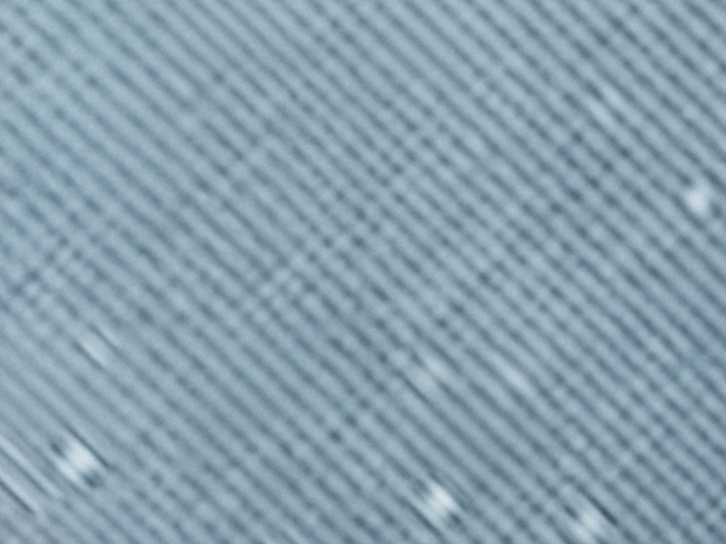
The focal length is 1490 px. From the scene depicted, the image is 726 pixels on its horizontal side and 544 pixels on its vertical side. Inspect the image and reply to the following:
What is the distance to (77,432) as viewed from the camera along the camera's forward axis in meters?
0.198

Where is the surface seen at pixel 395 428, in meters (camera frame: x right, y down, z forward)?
(0.004, 0.021, 0.197)

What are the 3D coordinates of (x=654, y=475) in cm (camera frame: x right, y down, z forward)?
(3.9, 2.7, 19.6)

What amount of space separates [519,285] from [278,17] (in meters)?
0.047

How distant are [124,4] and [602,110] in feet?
0.210

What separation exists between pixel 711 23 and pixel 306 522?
0.085m

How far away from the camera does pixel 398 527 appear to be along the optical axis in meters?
0.197

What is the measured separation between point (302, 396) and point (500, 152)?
0.041 m

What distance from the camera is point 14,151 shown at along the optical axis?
197 mm

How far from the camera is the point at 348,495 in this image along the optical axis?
19.7 cm

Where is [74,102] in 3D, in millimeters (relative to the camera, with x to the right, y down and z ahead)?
(-37, -22, 196)

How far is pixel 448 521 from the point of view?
197 millimetres

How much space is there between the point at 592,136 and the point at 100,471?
3.08 inches

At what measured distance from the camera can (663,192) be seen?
19.5cm

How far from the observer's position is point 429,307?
0.196 m

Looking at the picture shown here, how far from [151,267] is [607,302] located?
0.197 feet

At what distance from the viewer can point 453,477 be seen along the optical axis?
0.645 feet

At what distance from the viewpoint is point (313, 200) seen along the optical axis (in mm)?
196
